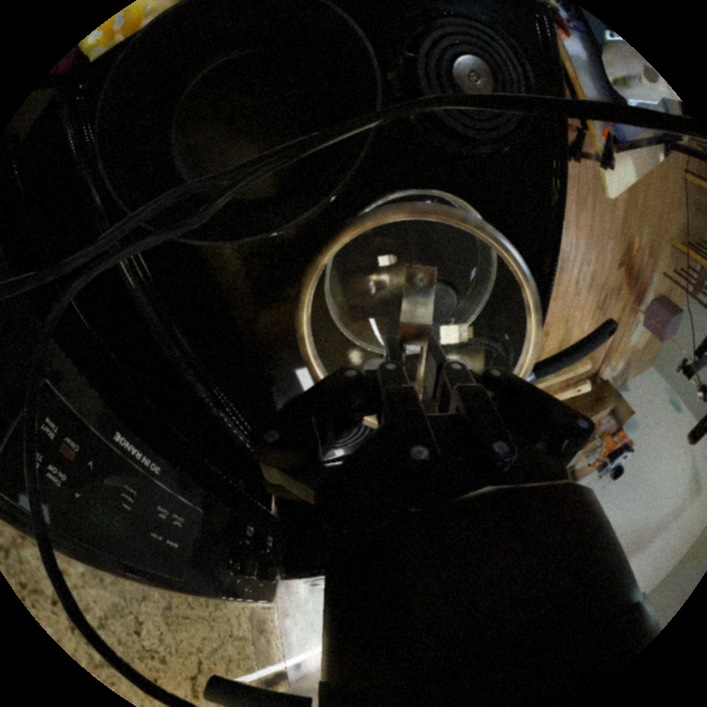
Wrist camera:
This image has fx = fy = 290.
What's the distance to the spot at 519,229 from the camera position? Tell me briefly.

It's about 31.0 cm away.

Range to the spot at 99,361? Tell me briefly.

Estimated at 19.1 cm.

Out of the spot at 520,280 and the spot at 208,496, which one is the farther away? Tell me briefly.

The spot at 208,496 lies farther out.

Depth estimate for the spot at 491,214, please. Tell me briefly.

29.3 cm.

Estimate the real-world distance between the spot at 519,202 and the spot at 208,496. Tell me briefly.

Close to 53.3 cm.

